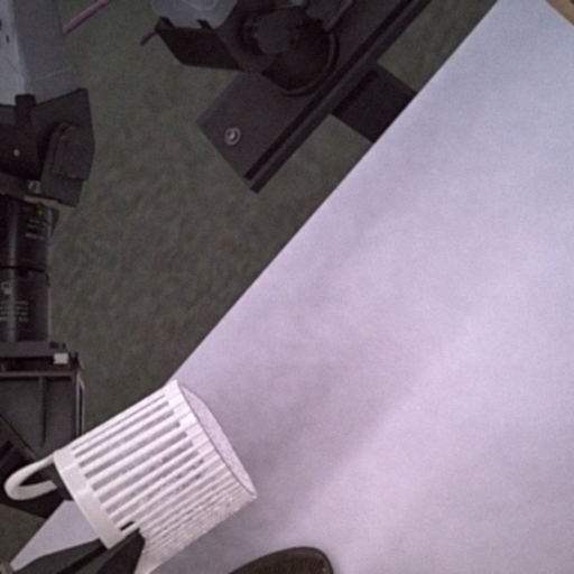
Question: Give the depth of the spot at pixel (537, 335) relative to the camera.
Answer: approximately 1.53 metres

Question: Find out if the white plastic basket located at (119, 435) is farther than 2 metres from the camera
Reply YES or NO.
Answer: NO

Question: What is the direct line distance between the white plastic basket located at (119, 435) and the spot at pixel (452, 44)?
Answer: approximately 1.23 metres

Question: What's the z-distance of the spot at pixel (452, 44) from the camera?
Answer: approximately 2.46 metres

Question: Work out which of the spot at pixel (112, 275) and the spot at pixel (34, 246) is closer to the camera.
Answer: the spot at pixel (34, 246)

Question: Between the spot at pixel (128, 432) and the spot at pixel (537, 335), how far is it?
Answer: approximately 0.35 metres

